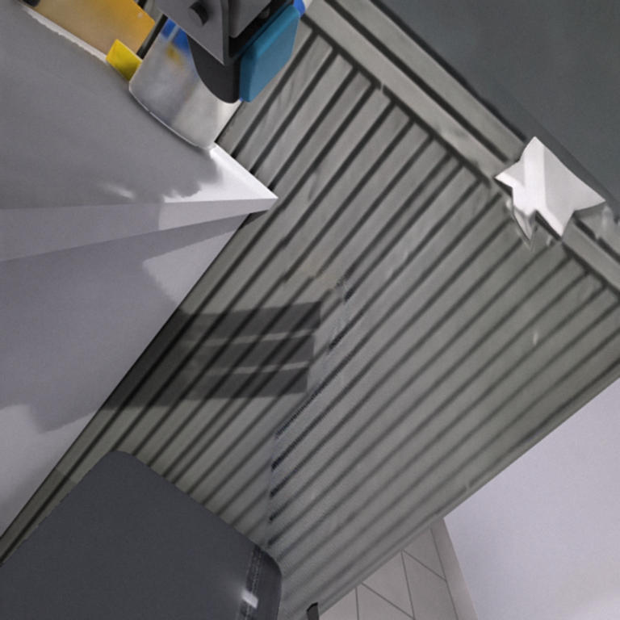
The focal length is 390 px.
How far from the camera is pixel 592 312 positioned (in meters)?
0.44

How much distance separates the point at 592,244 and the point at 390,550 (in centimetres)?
46.9

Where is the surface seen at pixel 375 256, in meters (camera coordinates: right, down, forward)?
(0.074, -0.060, 0.442)

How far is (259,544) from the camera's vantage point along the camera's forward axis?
0.57m

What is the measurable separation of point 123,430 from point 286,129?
44.0 cm

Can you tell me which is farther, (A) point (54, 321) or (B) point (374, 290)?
(B) point (374, 290)

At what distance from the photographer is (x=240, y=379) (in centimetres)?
49.9

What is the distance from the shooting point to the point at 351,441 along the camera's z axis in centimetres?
50.9

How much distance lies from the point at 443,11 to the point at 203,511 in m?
0.63

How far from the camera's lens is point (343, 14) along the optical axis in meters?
0.38

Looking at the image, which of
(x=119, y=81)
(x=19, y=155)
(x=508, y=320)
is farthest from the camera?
(x=508, y=320)

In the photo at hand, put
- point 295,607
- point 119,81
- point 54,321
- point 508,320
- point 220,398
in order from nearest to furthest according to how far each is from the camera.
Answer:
point 54,321, point 119,81, point 508,320, point 220,398, point 295,607

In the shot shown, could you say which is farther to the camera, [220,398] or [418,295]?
[220,398]

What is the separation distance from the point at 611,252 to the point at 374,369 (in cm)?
28.3

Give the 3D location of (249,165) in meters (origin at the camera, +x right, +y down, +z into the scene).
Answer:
(-0.066, -0.158, 0.427)

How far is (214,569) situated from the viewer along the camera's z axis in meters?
0.47

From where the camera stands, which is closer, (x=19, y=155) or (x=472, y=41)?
(x=19, y=155)

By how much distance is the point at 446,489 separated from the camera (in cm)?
51.5

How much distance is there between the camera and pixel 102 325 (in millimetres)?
255

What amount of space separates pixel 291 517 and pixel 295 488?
0.05m

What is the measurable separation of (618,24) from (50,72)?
471mm

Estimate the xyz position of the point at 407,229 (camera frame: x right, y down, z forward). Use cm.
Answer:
(10.7, -8.8, 43.1)

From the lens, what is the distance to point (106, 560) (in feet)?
1.31
